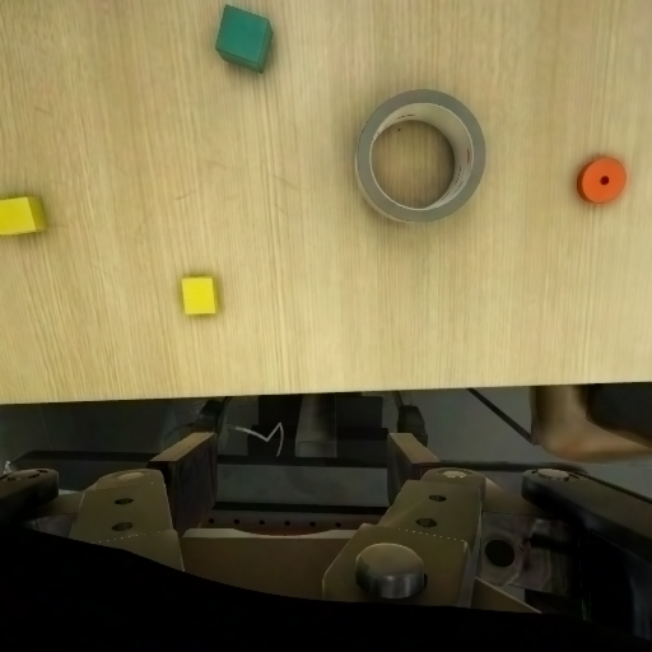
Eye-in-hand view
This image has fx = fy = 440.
Tell me: the orange ring seen at (590, 177) or the spot at pixel (154, 643), which is nearer the camera? Answer in a sentence. That's the spot at pixel (154, 643).
What's the camera's distance to the green block seen at (251, 51), in centimetres? Tell me briefly. 33.1 cm.
Say how far the orange ring seen at (590, 177) is from the spot at pixel (31, 313). Give it in centimetres. Tell me briefly. Estimated: 50.9 cm.
How far away does the spot at pixel (571, 513) sit from the point where this was shot, in centimetres? Tell me briefly. Roughly 7.5 cm from the viewpoint.
Please compare the spot at pixel (391, 498) and the spot at pixel (237, 66) and say which is nearer to the camera. Tell me briefly. Closer: the spot at pixel (391, 498)
the depth at the spot at pixel (31, 313), in centimetres? Answer in a sentence. Its depth is about 40.9 cm.
